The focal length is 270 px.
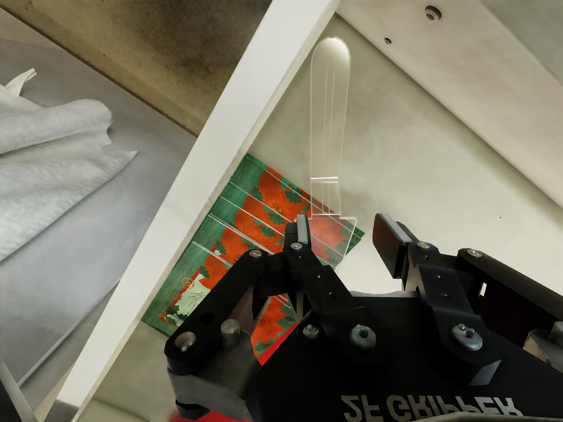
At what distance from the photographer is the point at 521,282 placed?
9.7 cm

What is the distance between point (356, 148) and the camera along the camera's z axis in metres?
0.212

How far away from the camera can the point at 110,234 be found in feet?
1.125

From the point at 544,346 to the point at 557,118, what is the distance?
100 millimetres

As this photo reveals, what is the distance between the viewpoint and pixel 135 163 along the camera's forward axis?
510 millimetres

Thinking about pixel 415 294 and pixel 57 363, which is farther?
pixel 57 363

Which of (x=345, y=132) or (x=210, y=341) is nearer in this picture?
(x=210, y=341)

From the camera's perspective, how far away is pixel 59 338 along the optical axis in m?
0.225

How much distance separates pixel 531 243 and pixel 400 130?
166mm

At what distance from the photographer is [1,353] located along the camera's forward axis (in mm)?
197

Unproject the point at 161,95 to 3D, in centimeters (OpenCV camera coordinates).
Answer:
(-40.4, -39.1, 89.8)

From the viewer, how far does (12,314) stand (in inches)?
8.62

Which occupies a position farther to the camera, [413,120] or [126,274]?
[413,120]

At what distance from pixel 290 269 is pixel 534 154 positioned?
17.6cm

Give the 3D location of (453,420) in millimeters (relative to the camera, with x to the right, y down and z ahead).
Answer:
(24, 29, 37)

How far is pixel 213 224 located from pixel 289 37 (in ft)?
0.563

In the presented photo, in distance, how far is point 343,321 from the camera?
7.2 cm
